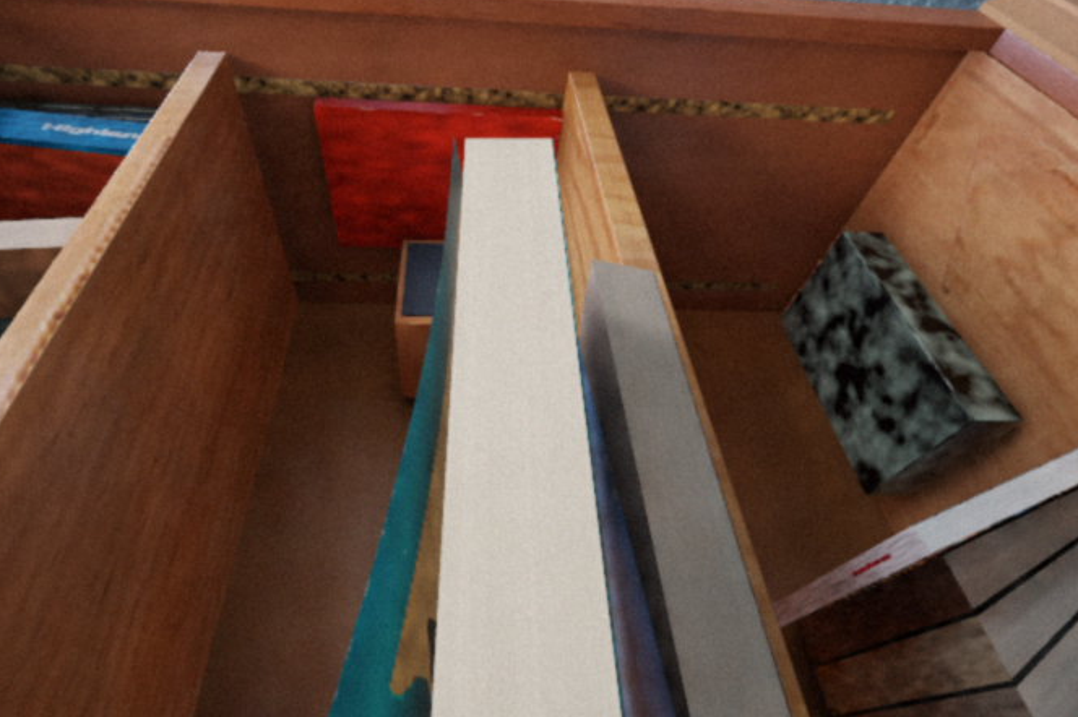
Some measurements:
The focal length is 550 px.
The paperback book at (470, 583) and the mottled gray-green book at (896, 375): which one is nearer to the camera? the paperback book
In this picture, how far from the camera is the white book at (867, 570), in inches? 12.7 in
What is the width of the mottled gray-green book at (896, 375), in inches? 5.7 in
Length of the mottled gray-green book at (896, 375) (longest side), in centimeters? 22.4 cm
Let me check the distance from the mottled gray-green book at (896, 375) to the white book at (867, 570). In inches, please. 9.5 in
